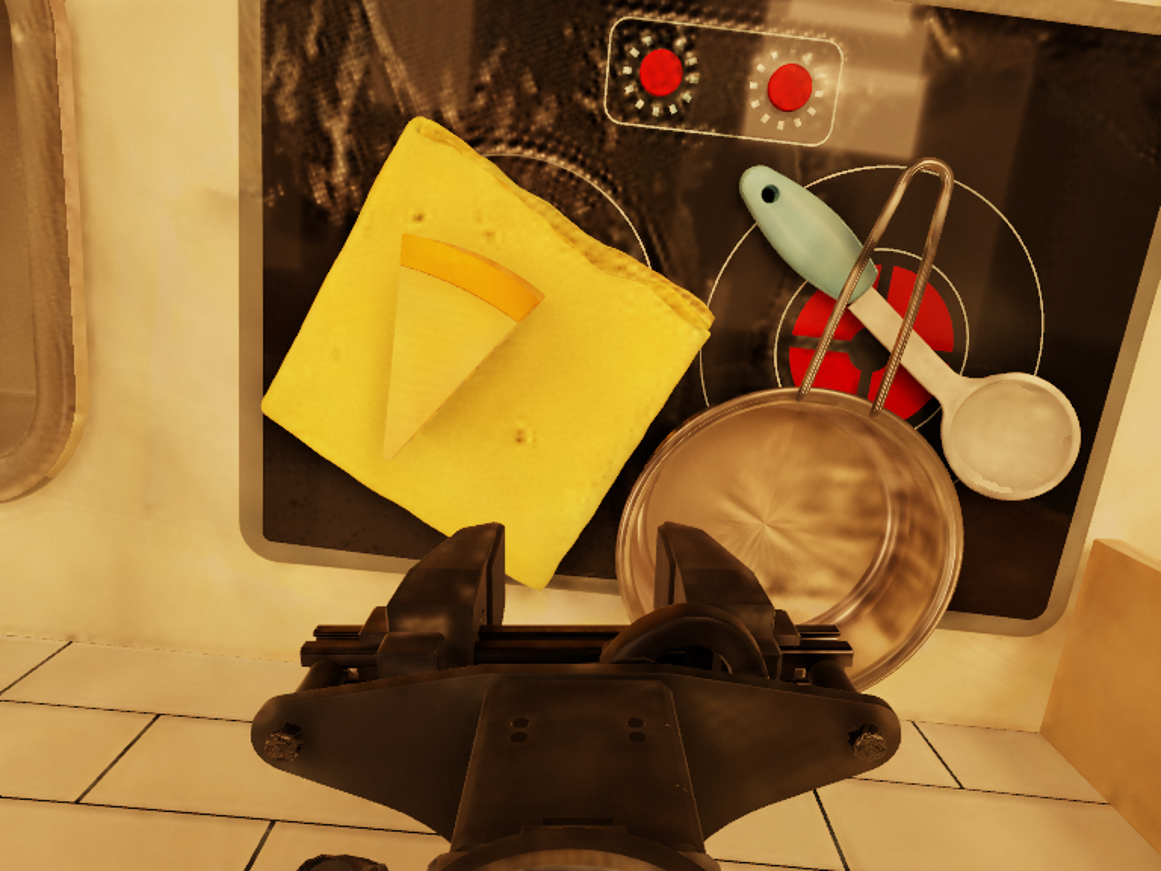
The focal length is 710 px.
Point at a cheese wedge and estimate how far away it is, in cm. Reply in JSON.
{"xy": [433, 340], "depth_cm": 17.4}
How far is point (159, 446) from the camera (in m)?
0.231
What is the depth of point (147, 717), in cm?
21.2
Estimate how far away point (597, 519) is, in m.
0.232
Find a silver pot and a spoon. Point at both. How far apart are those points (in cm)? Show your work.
Silver pot: pixel (744, 475), depth ≈ 22.7 cm
Spoon: pixel (1010, 458), depth ≈ 22.4 cm
Gap in the image plane ≈ 8.3 cm
Depth gap = 22.7 − 22.4 = 0.3 cm
Distance = √(gap in the image plane² + depth gap²) = √(8.3² + 0.3²) = 8.3 cm
